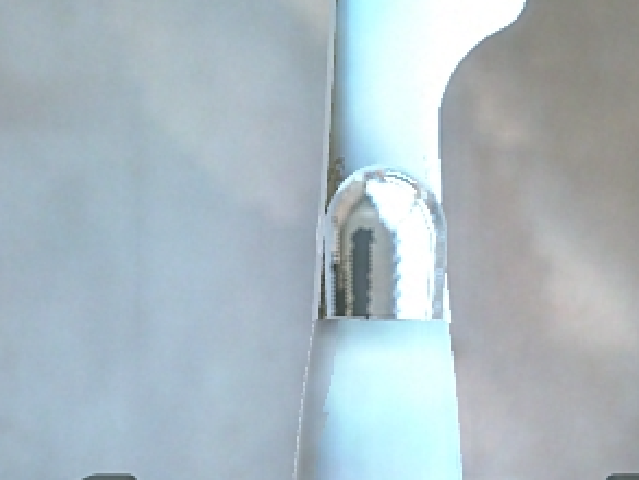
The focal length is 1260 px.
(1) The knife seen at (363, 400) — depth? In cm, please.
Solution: Approximately 11.2 cm
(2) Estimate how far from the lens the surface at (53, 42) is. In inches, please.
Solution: Approximately 7.6 in
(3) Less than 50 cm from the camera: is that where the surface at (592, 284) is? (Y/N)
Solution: Y
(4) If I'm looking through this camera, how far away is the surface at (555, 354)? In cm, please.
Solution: Approximately 19.2 cm
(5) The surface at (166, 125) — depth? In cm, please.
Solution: Approximately 19.8 cm
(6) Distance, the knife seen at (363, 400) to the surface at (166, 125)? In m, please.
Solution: Approximately 0.096 m
